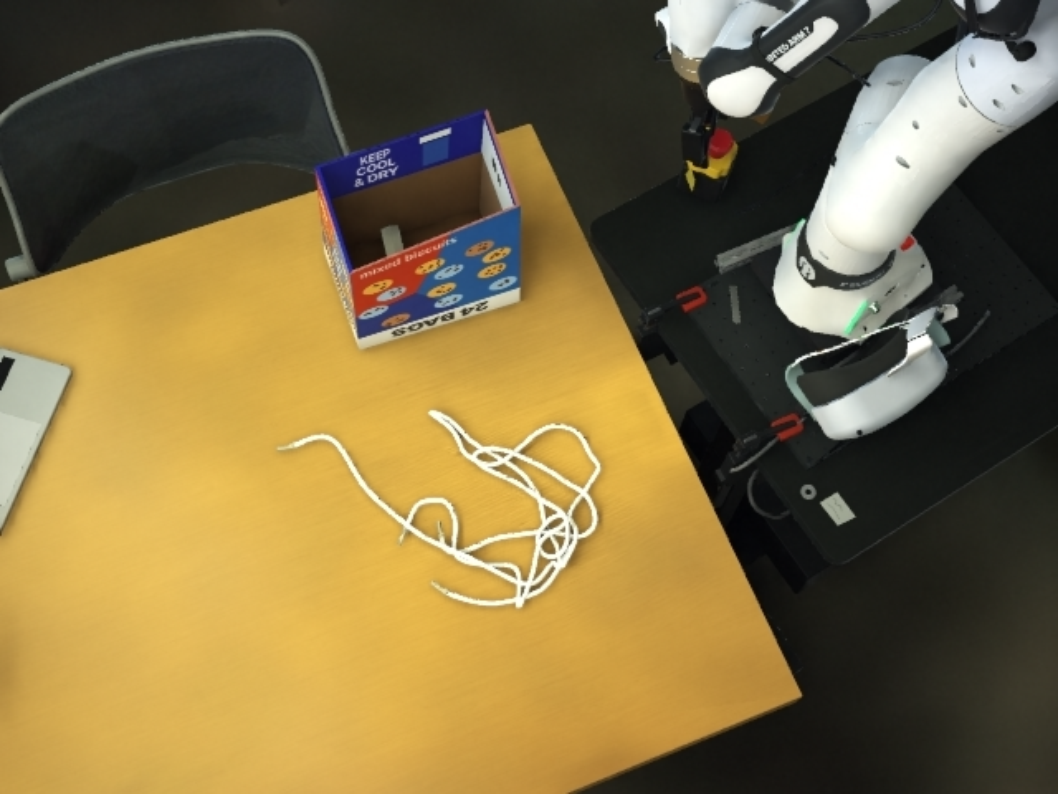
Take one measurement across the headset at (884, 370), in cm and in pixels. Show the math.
Actual size ≈ 20.8 cm
Opposite edges: (806, 408), (950, 339)
Apparent size = sqrt((950 - 806)^2 + (408 - 339)^2) = 160 px
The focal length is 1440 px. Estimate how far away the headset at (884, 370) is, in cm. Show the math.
Depth = focal length * actual size / apparent size = 1440 * 20.8 / 160 = 187.2 cm
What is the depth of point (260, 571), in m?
1.859
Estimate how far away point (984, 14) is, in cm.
135.8
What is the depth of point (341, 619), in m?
1.840
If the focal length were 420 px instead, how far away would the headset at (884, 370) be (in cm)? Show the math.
Depth = focal length * actual size / apparent size = 420 * 20.8 / 160 = 54.6 cm
